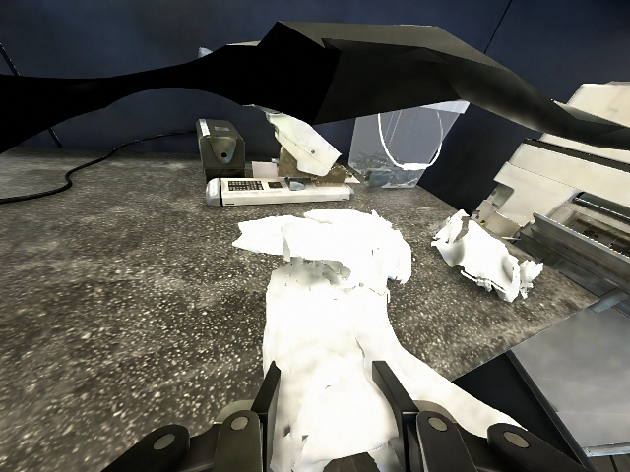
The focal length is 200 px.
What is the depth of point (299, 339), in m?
0.10
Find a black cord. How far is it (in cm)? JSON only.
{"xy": [48, 193], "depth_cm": 30.9}
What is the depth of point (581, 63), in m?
0.80
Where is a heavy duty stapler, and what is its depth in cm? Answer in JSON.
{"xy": [316, 156], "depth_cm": 39.0}
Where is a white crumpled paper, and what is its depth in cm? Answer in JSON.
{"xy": [502, 268], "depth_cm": 27.7}
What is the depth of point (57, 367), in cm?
15.5
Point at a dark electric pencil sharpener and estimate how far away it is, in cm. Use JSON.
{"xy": [225, 148], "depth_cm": 38.1}
